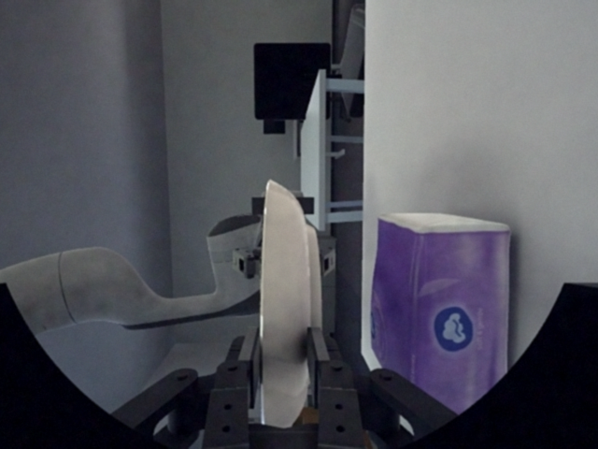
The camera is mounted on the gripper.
How far off is the white plate at (300, 303) from whoever took this picture (meters)? -> 0.164 metres
Distance of pixel (33, 303) from the lens (meters)? -> 0.388 metres
How long would a straight line from the white plate at (300, 303) to pixel (288, 298) be (meters)? -> 0.009 metres
Give the depth of pixel (492, 349) relative to the camera. Measure in meters. -> 0.195 metres
What's the camera's distance to pixel (288, 326) (meters)? -> 0.156 metres
Say the depth of pixel (434, 359). Measure in meters. -> 0.190 metres
